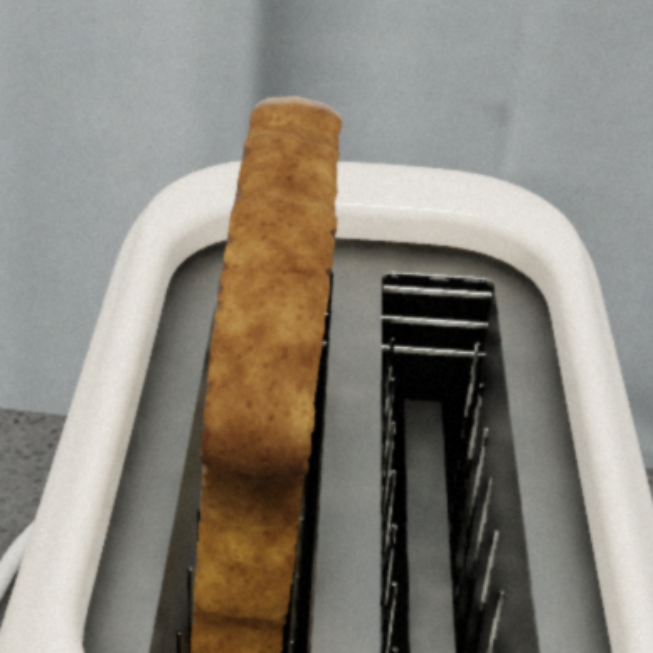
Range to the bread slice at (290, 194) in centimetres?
roughly 21.7 centimeters
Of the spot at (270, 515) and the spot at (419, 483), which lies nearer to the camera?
the spot at (270, 515)
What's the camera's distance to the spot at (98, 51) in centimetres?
roughly 43.3 centimeters
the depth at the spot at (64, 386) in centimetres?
roughly 49.3 centimeters
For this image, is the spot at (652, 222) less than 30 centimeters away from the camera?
nope
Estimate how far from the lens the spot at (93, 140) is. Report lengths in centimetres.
roughly 44.8 centimeters
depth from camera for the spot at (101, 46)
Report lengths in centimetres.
roughly 43.2 centimeters
